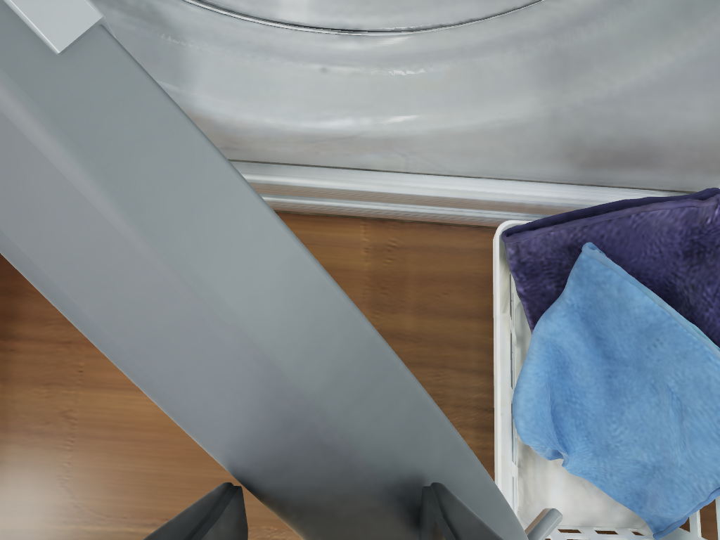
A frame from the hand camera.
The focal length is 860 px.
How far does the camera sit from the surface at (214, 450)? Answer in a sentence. The camera's distance to the surface at (214, 450) comes out to 10.9 cm.
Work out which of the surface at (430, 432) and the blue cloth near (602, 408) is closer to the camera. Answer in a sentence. Between the surface at (430, 432) and the blue cloth near (602, 408), the one that comes first in depth is the surface at (430, 432).
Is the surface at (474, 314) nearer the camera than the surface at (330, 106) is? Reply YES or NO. NO
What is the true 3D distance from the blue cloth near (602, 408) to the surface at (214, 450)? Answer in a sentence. The distance of the blue cloth near (602, 408) from the surface at (214, 450) is about 28.3 cm.
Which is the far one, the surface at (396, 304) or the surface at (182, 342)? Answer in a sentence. When the surface at (396, 304) and the surface at (182, 342) are compared by camera distance, the farther is the surface at (396, 304).
